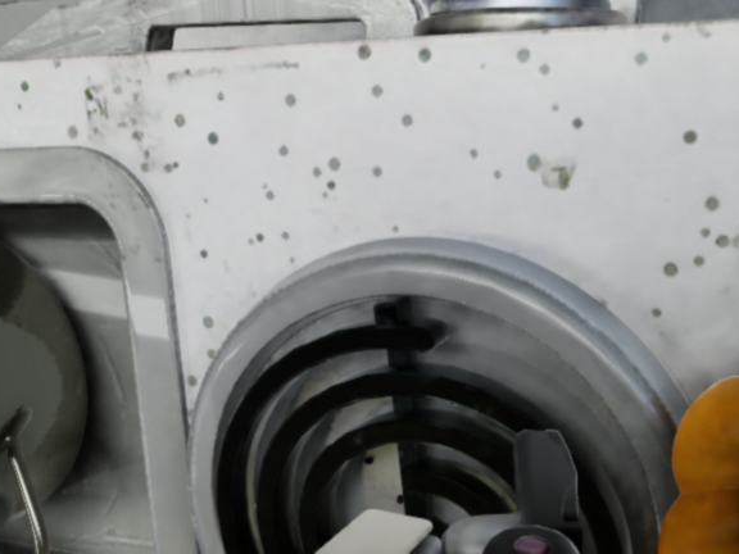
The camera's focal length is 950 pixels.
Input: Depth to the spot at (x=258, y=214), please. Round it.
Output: 24 cm
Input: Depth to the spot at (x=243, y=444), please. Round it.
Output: 23 cm
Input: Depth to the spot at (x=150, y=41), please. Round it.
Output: 40 cm
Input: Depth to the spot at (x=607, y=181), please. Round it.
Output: 20 cm
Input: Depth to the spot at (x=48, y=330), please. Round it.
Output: 34 cm
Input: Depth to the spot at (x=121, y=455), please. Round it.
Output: 36 cm
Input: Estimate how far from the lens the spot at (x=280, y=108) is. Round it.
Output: 23 cm
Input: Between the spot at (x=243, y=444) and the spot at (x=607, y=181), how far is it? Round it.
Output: 11 cm
